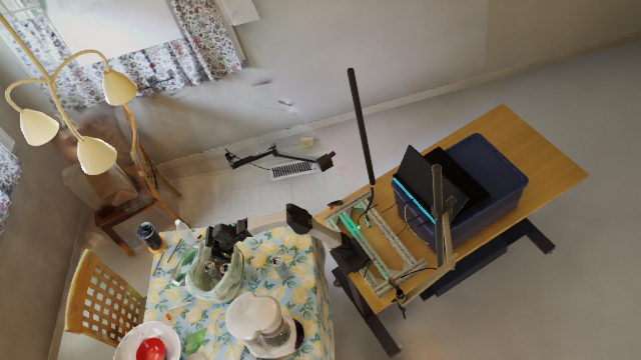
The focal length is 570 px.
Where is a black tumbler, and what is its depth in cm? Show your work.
Position in the image: (160, 242)
Edges: (139, 225), (163, 250)
Apparent size = sqrt((163 - 139)^2 + (250 - 225)^2) = 35 px
Real size ≈ 18.8 cm
Distance = focal length * real size / apparent size = 570 * 18.8 / 35 = 306.2 cm
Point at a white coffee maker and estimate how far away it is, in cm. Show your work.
Position in the image: (247, 306)
Edges: (245, 344), (281, 309)
Apparent size = sqrt((281 - 245)^2 + (344 - 309)^2) = 50 px
Real size ≈ 21.9 cm
Distance = focal length * real size / apparent size = 570 * 21.9 / 50 = 249.7 cm
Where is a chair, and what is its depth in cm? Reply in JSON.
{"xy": [74, 303], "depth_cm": 269.9}
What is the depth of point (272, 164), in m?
4.168
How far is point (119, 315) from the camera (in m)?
2.973
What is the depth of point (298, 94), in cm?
399.6
